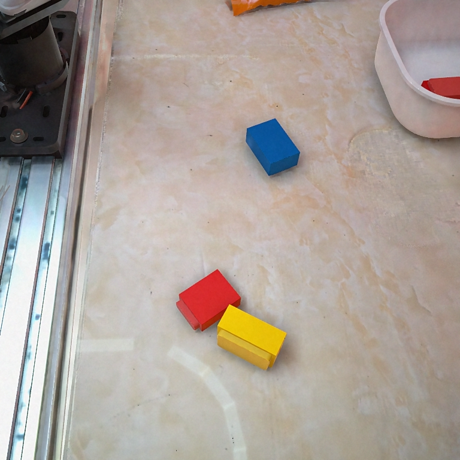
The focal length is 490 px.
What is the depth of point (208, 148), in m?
0.49
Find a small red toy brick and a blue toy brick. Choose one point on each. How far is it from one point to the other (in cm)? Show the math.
Small red toy brick: at (212, 293), depth ≈ 39.4 cm
Blue toy brick: at (276, 150), depth ≈ 46.2 cm
Difference across the image ≈ 13.7 cm
Depth difference = 46.2 − 39.4 = 6.8 cm
Distance = √(difference across the image² + depth difference²) = √(13.7² + 6.8²) = 15.3 cm
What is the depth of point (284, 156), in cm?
45.9
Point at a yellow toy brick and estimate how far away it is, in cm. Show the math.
Location: (245, 331)
Edge pixels: (218, 323), (278, 353)
Size in pixels = √((278 − 218)² + (353 − 323)²) = 67 px
Actual size ≈ 4.8 cm
Depth = focal length × actual size / size in pixels = 490 × 4.8 / 67 = 35.1 cm
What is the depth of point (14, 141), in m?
0.45
